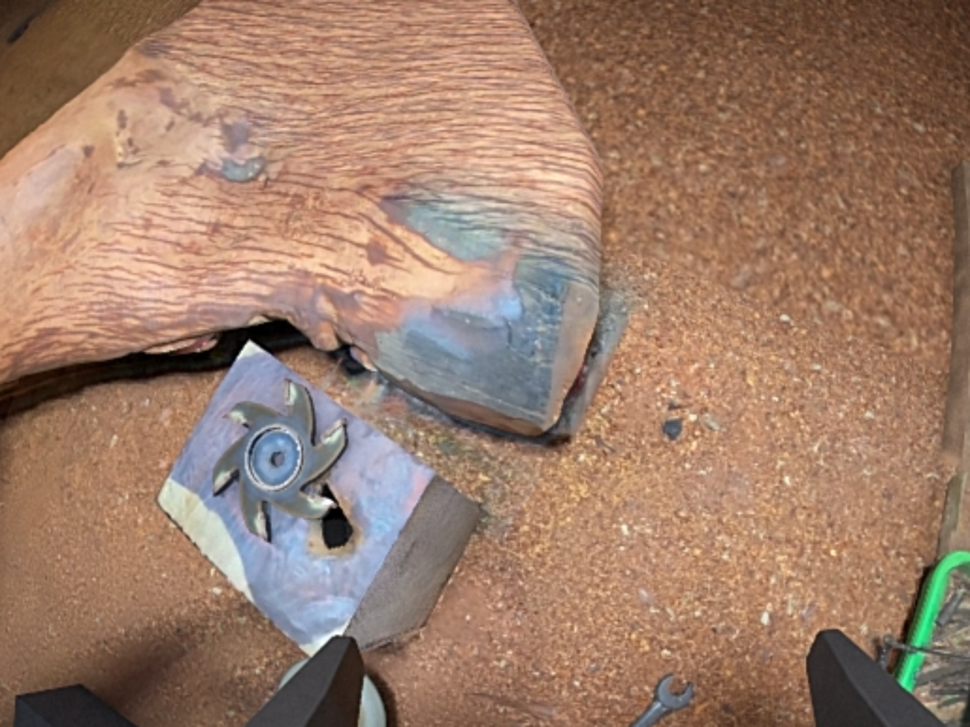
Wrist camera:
Question: Find the left/right offset of the silver open end wrench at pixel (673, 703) relative to the tips of the gripper.
Answer: Right 3.6 inches.

Question: The silver open end wrench: still ahead of the fingertips after they advance 10 inches in the direction they face?
Answer: No.

Question: What's the left-right separation from the fingertips to the spot at pixel (650, 323)?
Answer: Right 3.0 inches.

Question: In the wrist cam, what up/down offset separates the end effector's pointing axis from the silver open end wrench?
Answer: Down 12.7 inches.

Question: Identify the one nearer the gripper fingertips: the spot at pixel (413, 307) or the spot at pixel (306, 324).
Answer: The spot at pixel (413, 307).

